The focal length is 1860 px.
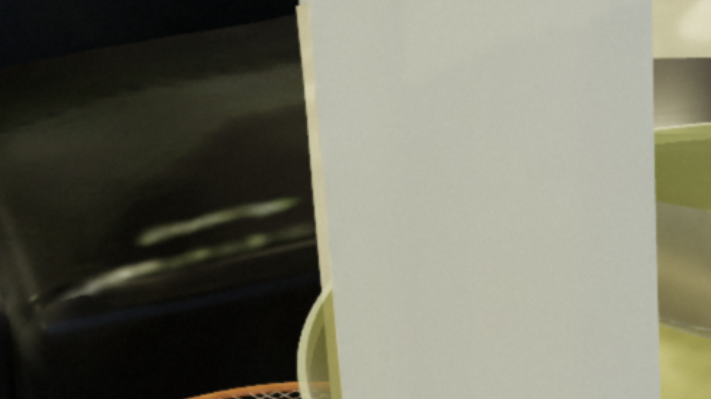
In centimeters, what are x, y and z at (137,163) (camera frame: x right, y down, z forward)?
(-17.8, -3.0, 154.3)

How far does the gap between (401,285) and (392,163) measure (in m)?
0.01

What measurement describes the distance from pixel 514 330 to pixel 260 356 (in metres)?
1.24

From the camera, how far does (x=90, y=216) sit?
1466 mm

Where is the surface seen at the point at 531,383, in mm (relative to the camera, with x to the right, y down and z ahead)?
(16, 17, 167)

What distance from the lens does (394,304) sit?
0.536ft

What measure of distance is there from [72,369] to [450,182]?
4.042ft

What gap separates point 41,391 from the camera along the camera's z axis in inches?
53.93

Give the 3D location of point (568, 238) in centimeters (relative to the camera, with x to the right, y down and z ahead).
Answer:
(1.9, 0.3, 16.2)

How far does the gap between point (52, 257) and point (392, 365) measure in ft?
4.16

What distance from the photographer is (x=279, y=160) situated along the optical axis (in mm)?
1529

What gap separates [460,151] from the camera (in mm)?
158

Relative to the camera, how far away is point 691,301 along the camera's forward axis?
345 millimetres

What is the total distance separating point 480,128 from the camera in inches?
6.20

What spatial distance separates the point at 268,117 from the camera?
160.8cm

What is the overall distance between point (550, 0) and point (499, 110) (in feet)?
0.03

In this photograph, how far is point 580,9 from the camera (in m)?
0.15

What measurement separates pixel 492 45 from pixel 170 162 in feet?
4.58
